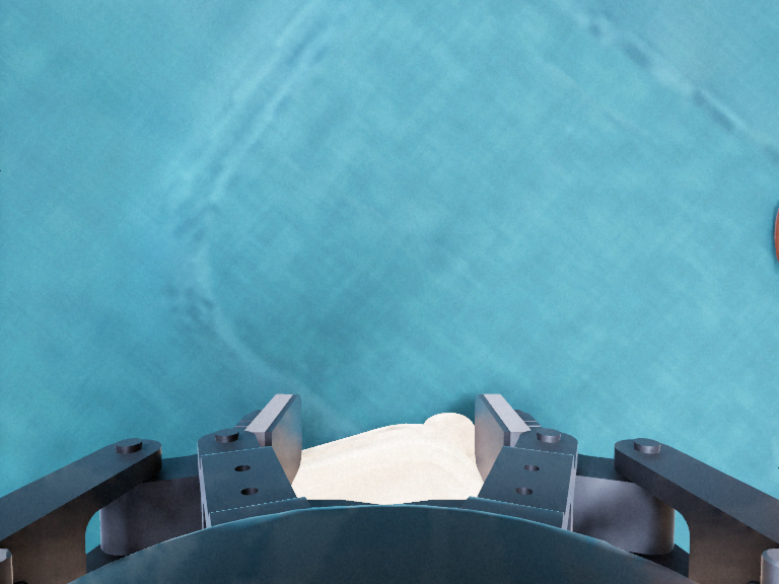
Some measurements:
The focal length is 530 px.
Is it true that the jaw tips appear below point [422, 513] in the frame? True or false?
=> False.
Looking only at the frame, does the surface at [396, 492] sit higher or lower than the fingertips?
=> Lower.
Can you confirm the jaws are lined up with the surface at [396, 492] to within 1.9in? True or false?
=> True.
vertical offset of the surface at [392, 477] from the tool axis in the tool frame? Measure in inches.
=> 0.7 down
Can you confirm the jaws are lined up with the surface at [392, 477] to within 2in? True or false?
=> True.
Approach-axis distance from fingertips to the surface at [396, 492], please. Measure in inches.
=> 0.2
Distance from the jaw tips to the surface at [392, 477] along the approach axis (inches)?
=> 0.3
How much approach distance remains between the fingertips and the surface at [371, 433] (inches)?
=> 0.3
